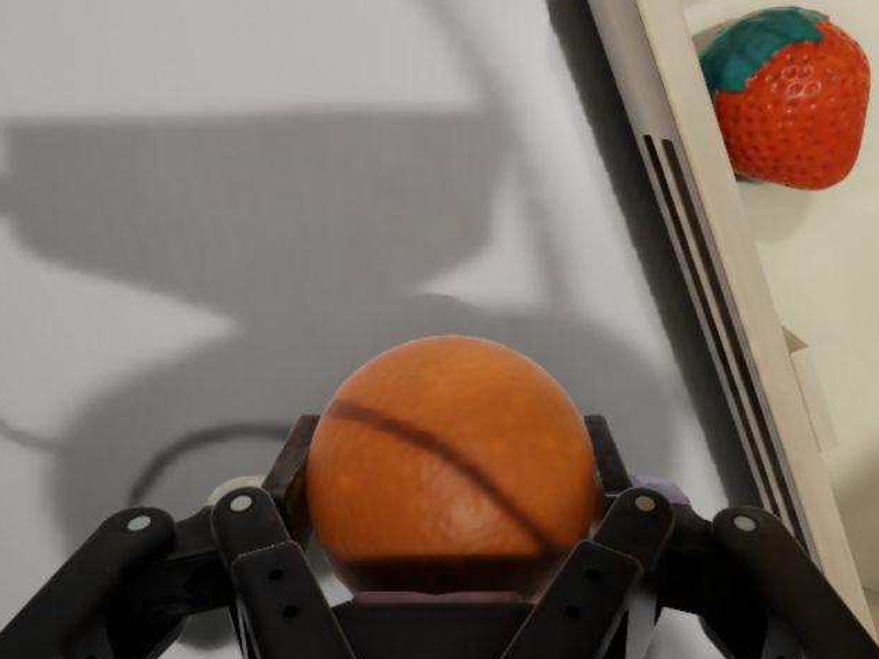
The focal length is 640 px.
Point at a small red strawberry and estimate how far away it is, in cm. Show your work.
Location: (762, 90)
Edges: (767, 8), (823, 189)
Size in pixels = sqrt((823 - 767)^2 + (189 - 8)^2) = 189 px
True size ≈ 4.8 cm
Distance = focal length * true size / size in pixels = 640 * 4.8 / 189 = 16.3 cm
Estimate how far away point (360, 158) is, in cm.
19.8
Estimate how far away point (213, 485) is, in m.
0.23
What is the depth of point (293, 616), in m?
0.10
